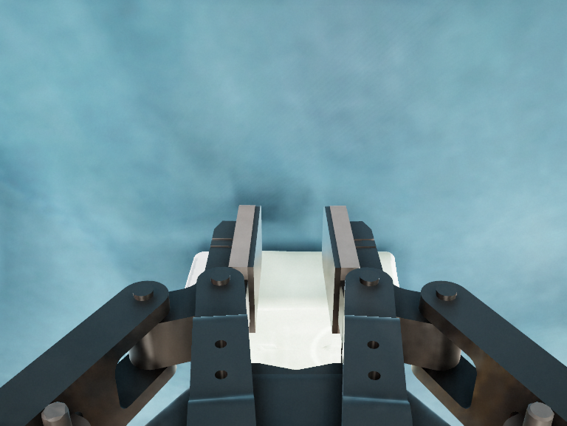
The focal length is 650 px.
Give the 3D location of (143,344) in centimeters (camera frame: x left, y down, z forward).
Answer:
(3.4, 3.2, 15.8)

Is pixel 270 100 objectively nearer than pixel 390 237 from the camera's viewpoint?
Yes

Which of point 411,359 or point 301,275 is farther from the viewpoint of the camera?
point 301,275

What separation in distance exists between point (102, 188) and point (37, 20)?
2.35 inches

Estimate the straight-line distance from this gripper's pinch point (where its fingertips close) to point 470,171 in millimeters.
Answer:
60

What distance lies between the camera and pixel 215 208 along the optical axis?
0.215 metres

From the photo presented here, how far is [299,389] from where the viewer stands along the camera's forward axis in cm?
13.1

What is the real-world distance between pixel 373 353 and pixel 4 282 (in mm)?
167

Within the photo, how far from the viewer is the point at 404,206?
21.4cm

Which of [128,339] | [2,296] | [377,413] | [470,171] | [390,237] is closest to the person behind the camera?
[377,413]

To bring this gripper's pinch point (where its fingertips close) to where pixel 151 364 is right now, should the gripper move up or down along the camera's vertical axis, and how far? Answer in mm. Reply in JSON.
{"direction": "down", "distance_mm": 29}

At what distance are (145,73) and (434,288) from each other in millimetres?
96

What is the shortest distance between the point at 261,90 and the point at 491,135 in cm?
7.0

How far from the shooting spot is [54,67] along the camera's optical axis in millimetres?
177

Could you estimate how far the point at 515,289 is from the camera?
246mm

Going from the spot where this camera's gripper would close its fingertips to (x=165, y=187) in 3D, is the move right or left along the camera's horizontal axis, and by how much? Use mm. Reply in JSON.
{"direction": "left", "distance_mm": 41}

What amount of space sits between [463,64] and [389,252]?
0.249 ft

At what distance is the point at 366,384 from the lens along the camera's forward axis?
0.124 meters

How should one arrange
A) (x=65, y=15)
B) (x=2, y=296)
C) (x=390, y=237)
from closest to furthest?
(x=65, y=15) → (x=390, y=237) → (x=2, y=296)

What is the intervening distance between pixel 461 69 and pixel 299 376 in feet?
0.314

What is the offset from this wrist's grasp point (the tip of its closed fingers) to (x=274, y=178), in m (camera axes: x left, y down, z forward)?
(0.006, -0.020, 0.005)

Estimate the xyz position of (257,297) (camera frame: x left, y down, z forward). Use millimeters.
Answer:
(8, 24, 187)

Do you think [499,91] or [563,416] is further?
[499,91]

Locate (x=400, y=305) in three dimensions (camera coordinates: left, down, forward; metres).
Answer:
(-0.029, 0.023, 0.162)

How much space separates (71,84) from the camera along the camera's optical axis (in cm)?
18.1

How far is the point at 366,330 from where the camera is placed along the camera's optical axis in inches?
5.42

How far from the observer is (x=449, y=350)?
15.9cm
